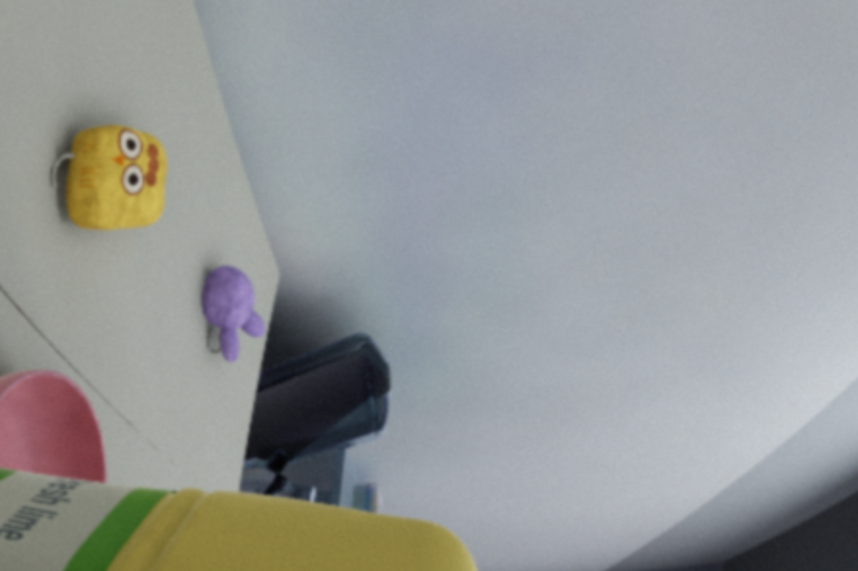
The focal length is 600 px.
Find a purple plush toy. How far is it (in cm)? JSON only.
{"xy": [231, 301], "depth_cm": 62.6}
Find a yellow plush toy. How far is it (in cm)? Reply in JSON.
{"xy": [131, 182], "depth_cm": 39.4}
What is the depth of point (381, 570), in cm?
11.0
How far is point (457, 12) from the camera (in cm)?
57.3
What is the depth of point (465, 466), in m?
1.670
